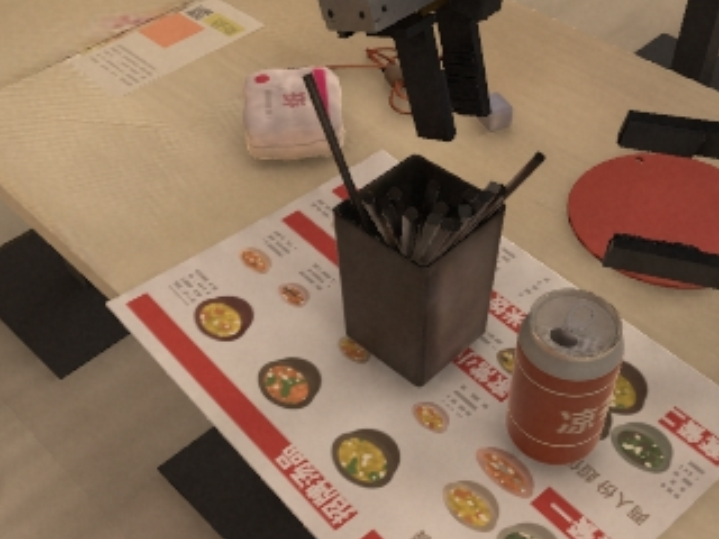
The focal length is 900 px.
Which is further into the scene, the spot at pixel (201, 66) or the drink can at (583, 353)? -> the spot at pixel (201, 66)
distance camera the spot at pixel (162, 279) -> ~76cm
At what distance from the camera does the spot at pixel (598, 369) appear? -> ~54cm
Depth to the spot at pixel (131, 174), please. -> ~86cm
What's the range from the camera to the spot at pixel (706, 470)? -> ~61cm
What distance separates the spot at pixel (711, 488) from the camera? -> ~61cm
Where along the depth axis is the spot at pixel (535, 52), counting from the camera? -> ~99cm
